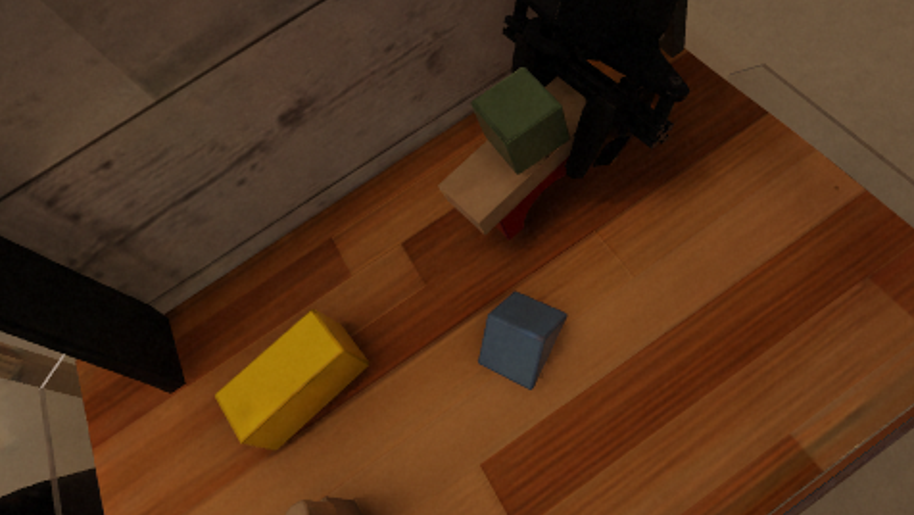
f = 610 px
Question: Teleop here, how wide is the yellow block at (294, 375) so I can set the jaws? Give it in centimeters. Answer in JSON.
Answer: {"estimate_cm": 3.9}

